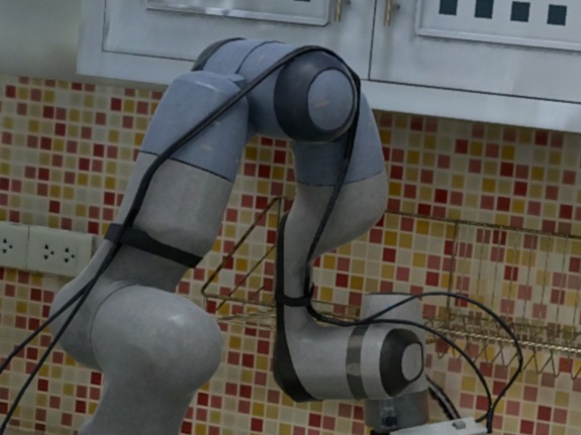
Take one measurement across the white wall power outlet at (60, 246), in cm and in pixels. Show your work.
Real size ≈ 7.4 cm
Edge pixels: (56, 274), (63, 230)
Size in the image = sqrt((63 - 56)^2 + (274 - 230)^2) = 45 px
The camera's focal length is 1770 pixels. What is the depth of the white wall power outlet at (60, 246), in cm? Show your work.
Distance from the camera = focal length * real size / size in the image = 1770 * 7.4 / 45 = 291.1 cm
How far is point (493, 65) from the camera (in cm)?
226.3
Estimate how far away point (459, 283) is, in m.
2.673
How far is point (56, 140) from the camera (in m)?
2.886
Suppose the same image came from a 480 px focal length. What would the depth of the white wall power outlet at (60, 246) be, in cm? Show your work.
Distance from the camera = focal length * real size / size in the image = 480 * 7.4 / 45 = 78.9 cm
